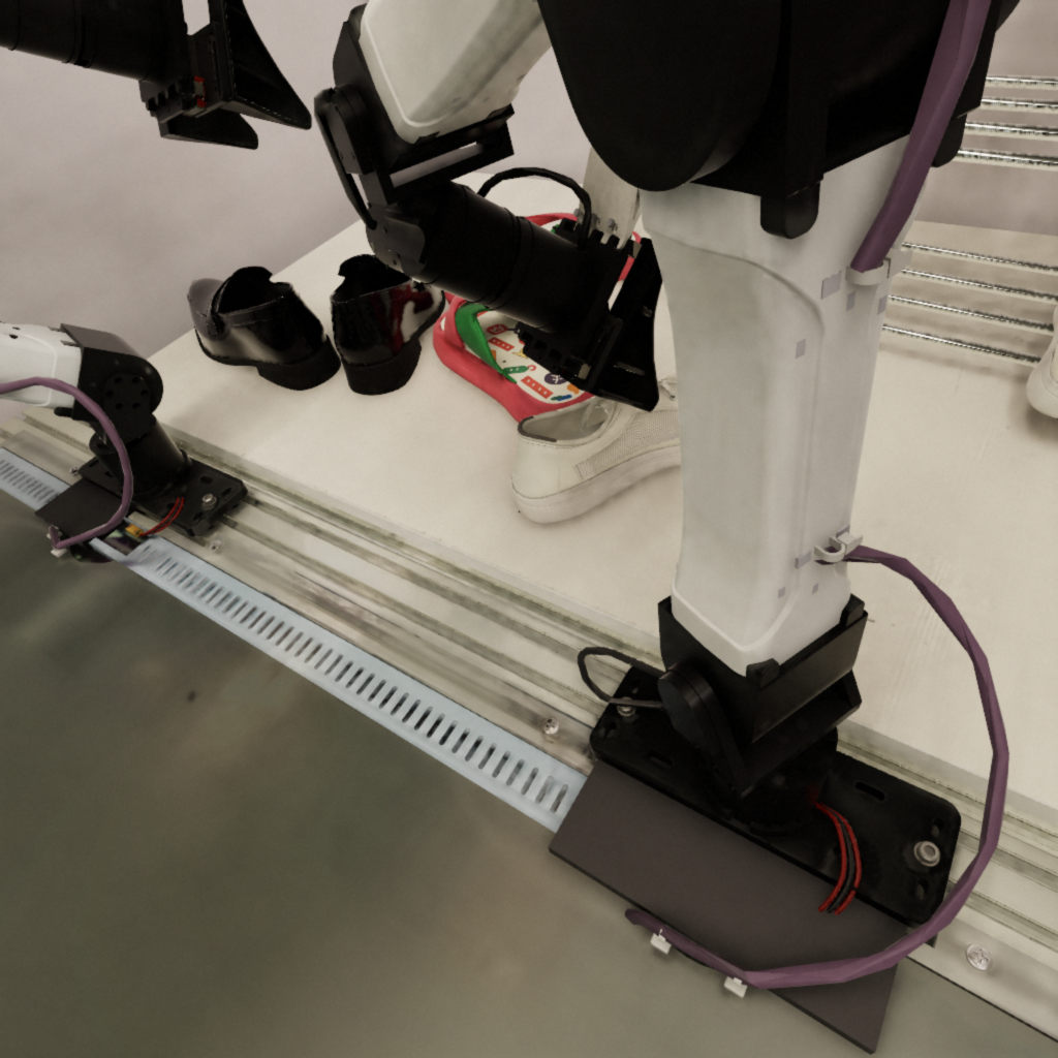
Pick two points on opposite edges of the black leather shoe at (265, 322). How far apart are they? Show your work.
Actual span ≈ 10.8 cm
Edge pixels: (249, 365), (282, 282)
Span in the image = √((282 − 249)² + (365 − 282)²) = 89 px
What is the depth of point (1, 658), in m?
0.57
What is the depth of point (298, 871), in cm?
41.8
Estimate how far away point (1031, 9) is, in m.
0.68
